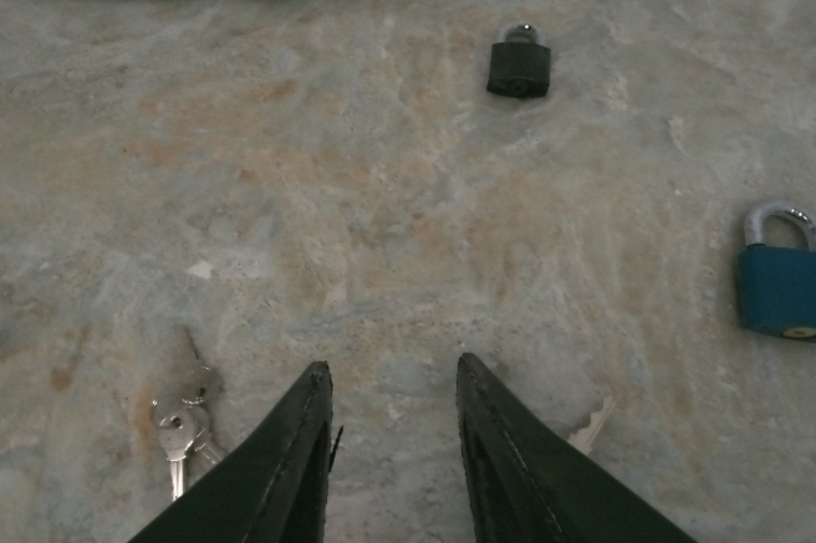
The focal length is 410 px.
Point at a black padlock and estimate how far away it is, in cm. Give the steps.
Location: (516, 80)
Edge pixels: (490, 57), (550, 61)
Apparent size = sqrt((550 - 490)^2 + (61 - 57)^2) = 60 px
Physical size ≈ 3.2 cm
Distance = focal length * physical size / apparent size = 410 * 3.2 / 60 = 21.9 cm
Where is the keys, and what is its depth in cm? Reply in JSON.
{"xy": [188, 436], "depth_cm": 16.0}
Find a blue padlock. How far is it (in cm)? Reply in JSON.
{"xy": [807, 288], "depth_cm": 15.9}
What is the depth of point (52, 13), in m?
0.271
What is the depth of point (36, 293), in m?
0.192
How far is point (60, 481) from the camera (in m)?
0.160
